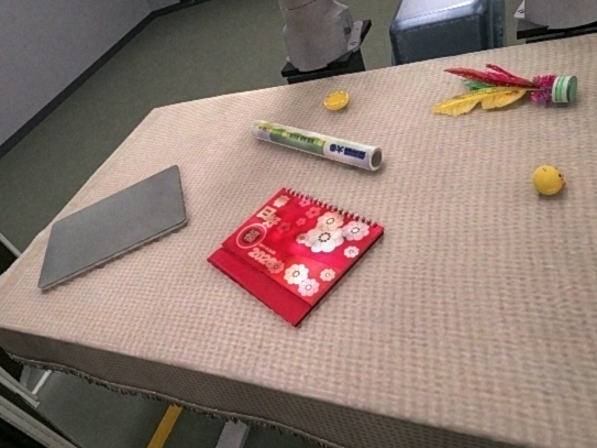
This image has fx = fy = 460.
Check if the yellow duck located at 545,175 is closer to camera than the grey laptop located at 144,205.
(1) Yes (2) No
1
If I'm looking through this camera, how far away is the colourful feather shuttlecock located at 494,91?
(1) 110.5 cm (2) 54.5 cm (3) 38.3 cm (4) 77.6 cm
4
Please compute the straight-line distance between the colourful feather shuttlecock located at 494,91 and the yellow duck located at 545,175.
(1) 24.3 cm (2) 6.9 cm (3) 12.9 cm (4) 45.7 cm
1
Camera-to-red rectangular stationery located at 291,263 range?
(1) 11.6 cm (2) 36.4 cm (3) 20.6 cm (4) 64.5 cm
4
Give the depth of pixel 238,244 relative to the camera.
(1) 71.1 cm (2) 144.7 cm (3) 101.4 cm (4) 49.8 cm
1
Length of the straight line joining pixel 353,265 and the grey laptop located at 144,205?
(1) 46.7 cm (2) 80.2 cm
1
